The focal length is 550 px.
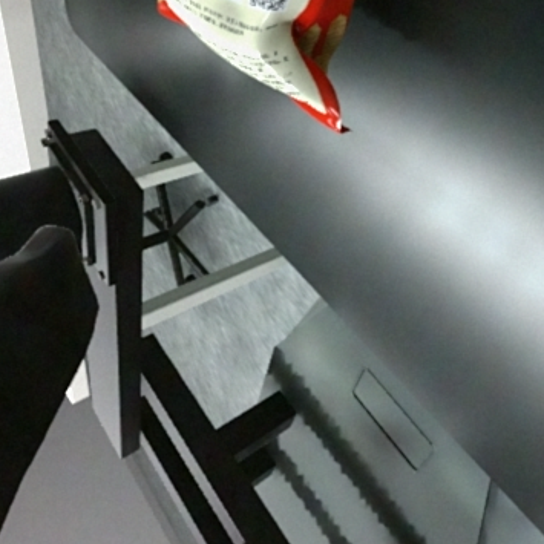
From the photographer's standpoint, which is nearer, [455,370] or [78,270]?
[78,270]

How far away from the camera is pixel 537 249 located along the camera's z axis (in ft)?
0.766

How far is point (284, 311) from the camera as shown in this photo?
2.086m

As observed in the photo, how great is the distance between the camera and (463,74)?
230 millimetres

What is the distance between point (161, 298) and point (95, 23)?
2.618ft

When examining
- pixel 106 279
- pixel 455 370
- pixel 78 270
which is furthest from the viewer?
pixel 106 279

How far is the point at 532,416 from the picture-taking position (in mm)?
274

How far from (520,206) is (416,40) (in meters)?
0.093

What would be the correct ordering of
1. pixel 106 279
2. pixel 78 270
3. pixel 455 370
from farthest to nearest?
pixel 106 279
pixel 455 370
pixel 78 270

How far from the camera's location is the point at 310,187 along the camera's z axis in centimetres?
36.1

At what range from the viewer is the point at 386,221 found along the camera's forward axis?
0.311m

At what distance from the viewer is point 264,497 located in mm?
962

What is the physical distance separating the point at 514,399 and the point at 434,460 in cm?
28.0

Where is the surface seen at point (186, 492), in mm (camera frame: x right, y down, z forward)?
(-110, 299, 826)

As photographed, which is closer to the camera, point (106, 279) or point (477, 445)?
point (477, 445)

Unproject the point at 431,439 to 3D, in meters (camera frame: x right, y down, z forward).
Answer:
(0.153, 0.157, 0.525)

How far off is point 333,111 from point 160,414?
59.2 cm

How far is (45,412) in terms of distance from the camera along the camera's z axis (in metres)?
0.102

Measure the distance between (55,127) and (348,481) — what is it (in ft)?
1.680

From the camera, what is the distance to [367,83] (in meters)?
0.282

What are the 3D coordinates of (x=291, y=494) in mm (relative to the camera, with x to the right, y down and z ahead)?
(36, 323, 859)

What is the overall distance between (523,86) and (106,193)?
0.367m
